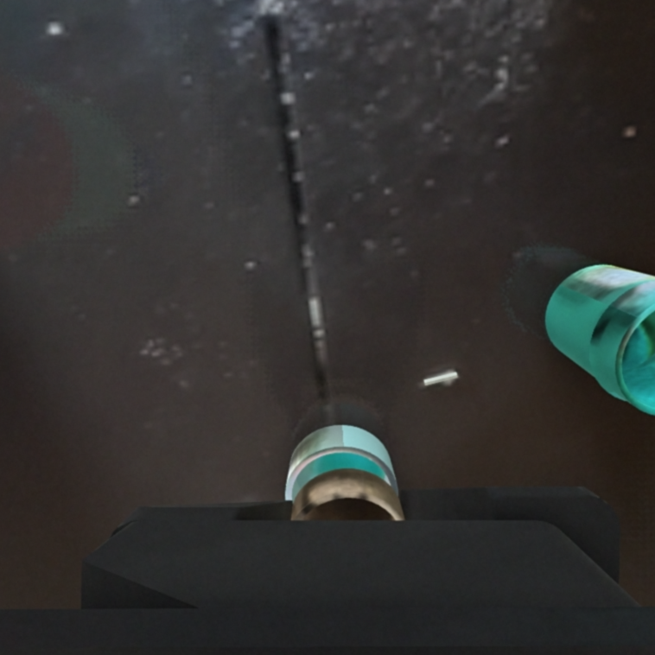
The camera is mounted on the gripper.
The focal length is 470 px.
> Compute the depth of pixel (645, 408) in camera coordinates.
The depth is 12.1 cm.
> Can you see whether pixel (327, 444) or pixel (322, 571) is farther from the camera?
Pixel (327, 444) is more distant.
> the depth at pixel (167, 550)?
Looks like 6.7 cm.
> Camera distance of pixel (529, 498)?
Its depth is about 7.4 cm.
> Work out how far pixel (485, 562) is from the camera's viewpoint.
Roughly 6.2 cm from the viewpoint.
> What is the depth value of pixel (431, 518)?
Roughly 10.9 cm.
